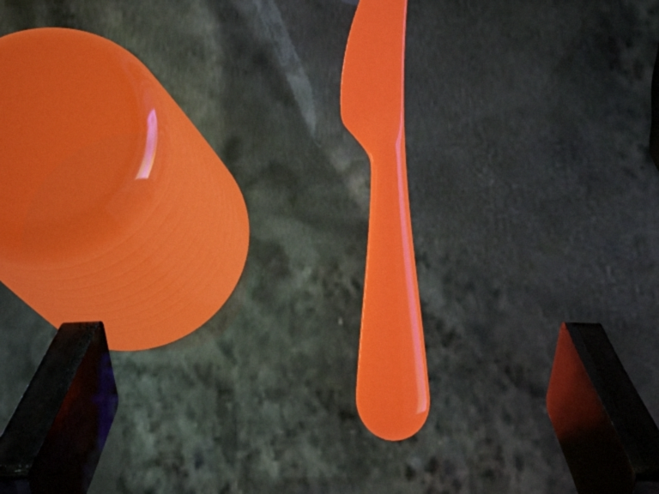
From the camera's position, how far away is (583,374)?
12.1cm

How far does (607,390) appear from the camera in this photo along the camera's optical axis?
0.382 feet

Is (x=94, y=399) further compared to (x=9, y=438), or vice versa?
(x=94, y=399)

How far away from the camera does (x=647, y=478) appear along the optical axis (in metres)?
0.102

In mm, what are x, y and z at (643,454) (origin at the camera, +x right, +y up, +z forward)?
(46, -30, 105)

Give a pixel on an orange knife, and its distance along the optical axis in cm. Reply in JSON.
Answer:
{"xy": [388, 271], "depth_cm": 22.9}

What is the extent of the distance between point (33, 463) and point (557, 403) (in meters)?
0.092

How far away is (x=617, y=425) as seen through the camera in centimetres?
11.0

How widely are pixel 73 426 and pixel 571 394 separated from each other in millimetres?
86

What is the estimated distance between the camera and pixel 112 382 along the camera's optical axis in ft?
0.459

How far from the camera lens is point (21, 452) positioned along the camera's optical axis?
0.105 meters

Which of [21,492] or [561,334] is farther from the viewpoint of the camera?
[561,334]

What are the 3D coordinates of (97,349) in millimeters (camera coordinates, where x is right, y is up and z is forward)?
(-42, -19, 130)

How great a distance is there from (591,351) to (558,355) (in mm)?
11

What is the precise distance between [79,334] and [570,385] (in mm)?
88

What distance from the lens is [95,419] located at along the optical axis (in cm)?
13.0

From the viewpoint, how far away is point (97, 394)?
130 mm
